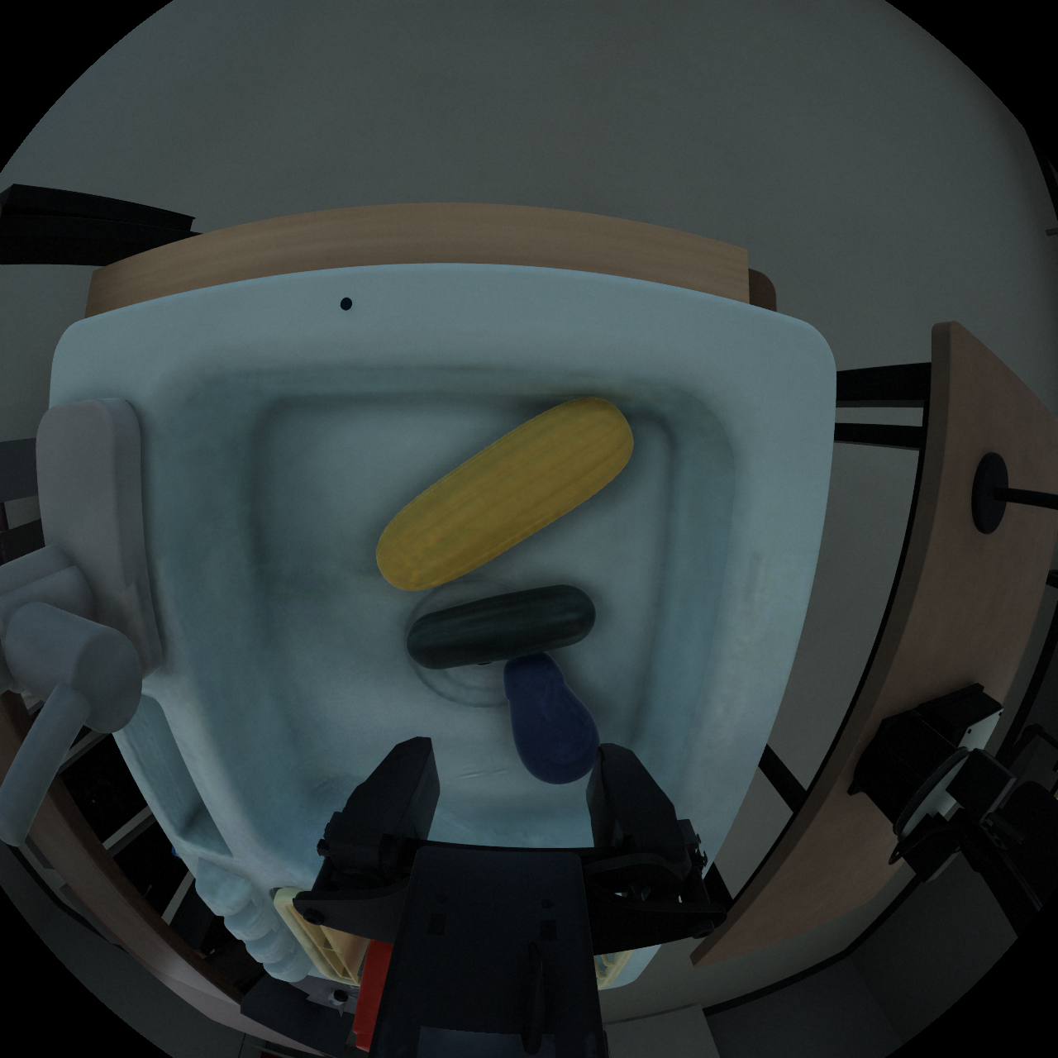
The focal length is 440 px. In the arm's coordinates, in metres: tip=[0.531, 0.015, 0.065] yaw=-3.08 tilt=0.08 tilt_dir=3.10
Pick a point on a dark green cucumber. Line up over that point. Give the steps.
Dark green cucumber: at (549, 616)
Spot straight below the gripper: (507, 689)
Error right in the picture ≈ 0.014 m
Error up in the picture ≈ 0.044 m
Picture right, in the arm's axes = (cos(yaw), sin(yaw)) = (cos(-3.08), sin(-3.08)) = (-0.998, -0.062)
Picture up, in the arm's axes = (-sin(yaw), cos(yaw)) = (0.062, -0.998)
Move = error right · picture right + error up · picture up = 0.014 · (-0.998, -0.062) + 0.044 · (0.062, -0.998) = (-0.011, -0.045) m
Goal = tip + move = (0.531, 0.015) + (-0.011, -0.045) = (0.520, -0.030) m
Length of the move = √((-0.011)² + (-0.045)²) = 0.046 m
Lined up to begin with (within 0.02 m)? 0.046 ≥ 0.02, so no
